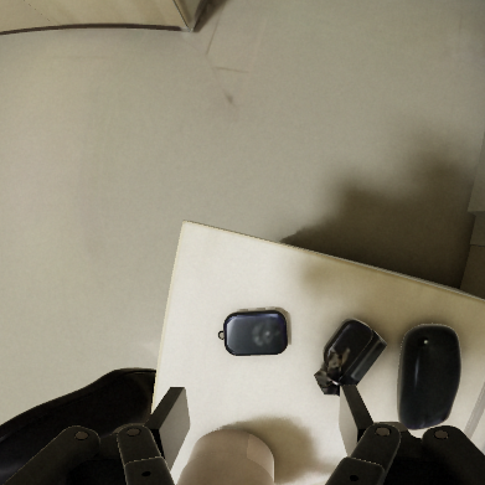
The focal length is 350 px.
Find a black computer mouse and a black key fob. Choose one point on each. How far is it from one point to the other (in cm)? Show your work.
Black computer mouse: at (434, 350), depth ≈ 28.1 cm
Black key fob: at (236, 330), depth ≈ 29.9 cm
Offset across the image ≈ 17.3 cm
Depth offset = 29.9 - 28.1 = 1.8 cm
Total distance = √(offset across the image² + depth offset²) = √(17.3² + 1.8²) = 17.4 cm
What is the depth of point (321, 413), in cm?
32.1
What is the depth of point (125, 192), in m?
1.023
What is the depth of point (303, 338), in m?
0.310
